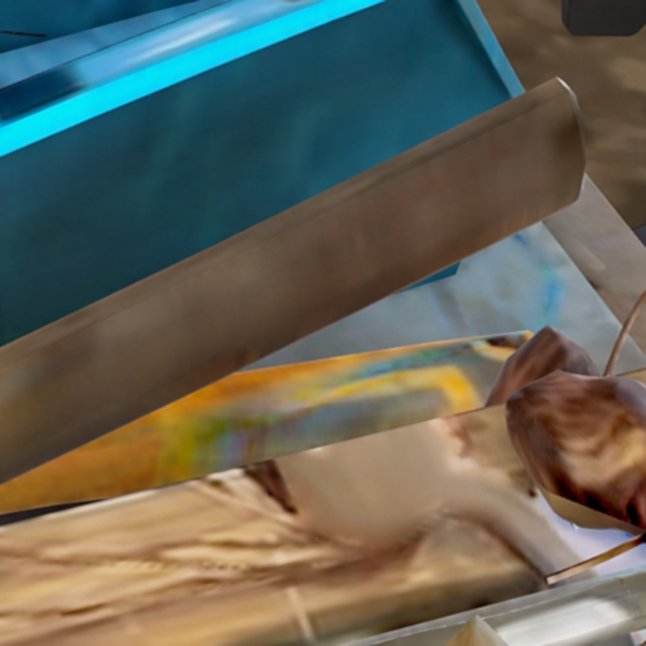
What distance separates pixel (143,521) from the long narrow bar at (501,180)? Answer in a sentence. That's roughly 103 millimetres.
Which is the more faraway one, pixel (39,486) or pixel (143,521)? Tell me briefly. pixel (39,486)
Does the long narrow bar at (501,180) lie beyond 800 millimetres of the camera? No.
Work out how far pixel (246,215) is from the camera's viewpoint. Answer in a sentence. I'd estimate 557 millimetres.
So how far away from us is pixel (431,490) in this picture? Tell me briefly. About 432 millimetres from the camera.
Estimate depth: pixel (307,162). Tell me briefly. 554 millimetres.
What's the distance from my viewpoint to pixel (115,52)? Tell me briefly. Around 490 millimetres.
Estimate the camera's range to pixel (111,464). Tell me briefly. About 530 millimetres from the camera.
